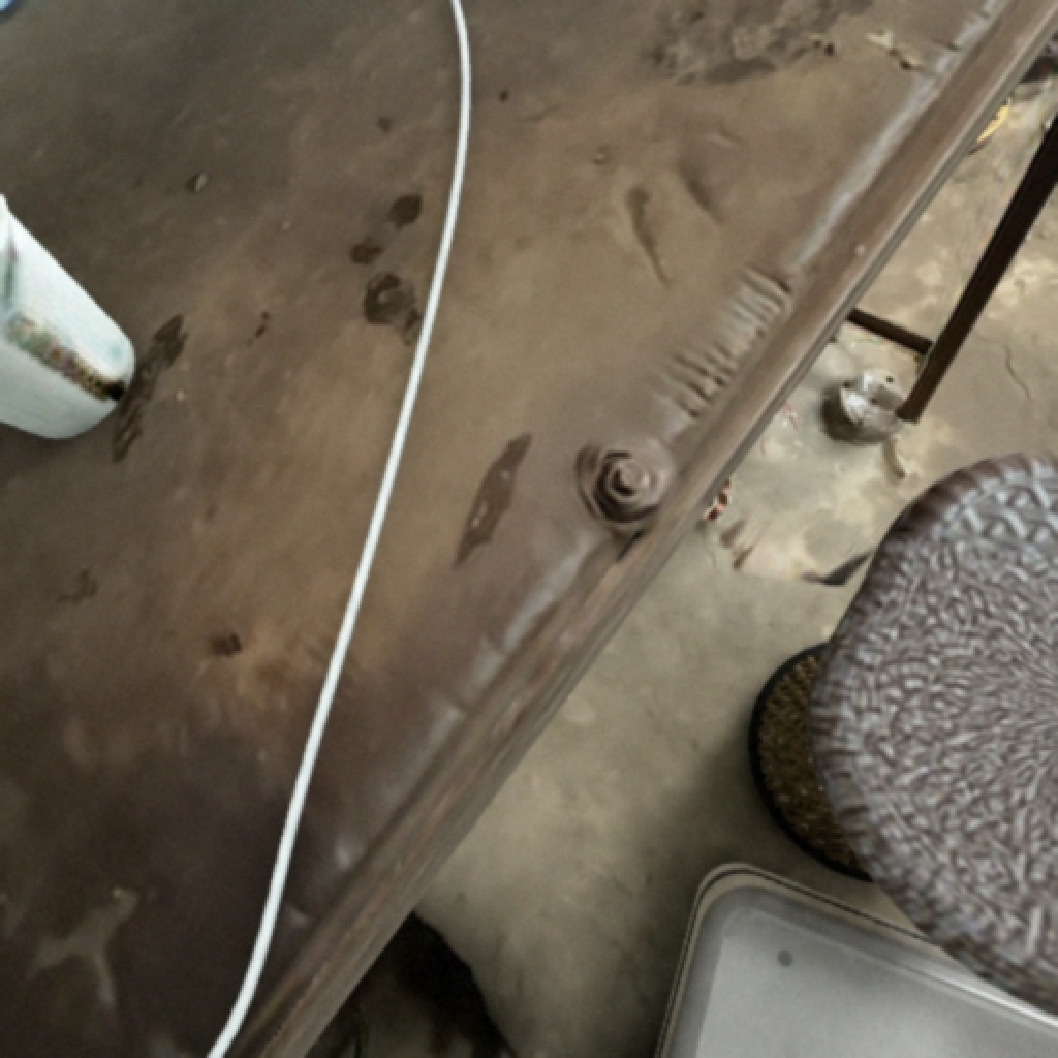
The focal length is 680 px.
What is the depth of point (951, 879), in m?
0.363
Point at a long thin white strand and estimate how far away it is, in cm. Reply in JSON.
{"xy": [313, 747], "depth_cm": 14.0}
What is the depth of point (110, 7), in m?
0.259
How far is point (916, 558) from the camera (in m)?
0.417
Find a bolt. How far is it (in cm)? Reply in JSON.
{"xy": [612, 476], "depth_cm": 14.3}
